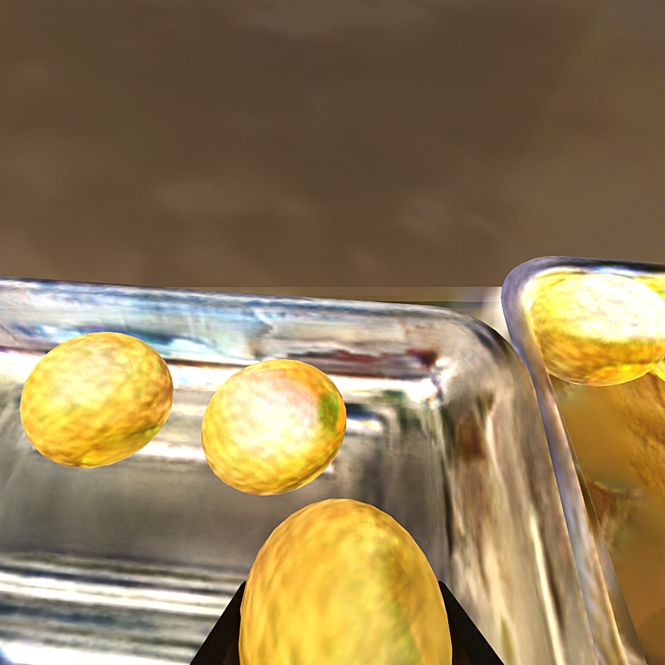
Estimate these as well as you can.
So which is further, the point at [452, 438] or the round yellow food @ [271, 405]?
Farther: the point at [452, 438]
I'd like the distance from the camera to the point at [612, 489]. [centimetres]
Close to 15.0 cm.
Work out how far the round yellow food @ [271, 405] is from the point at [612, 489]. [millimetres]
Approximately 157 mm.
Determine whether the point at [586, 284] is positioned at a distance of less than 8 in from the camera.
Yep.
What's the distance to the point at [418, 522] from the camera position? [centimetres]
The point at [418, 522] sits about 14.6 cm away.
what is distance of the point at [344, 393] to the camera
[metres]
Its depth is about 0.175 m.
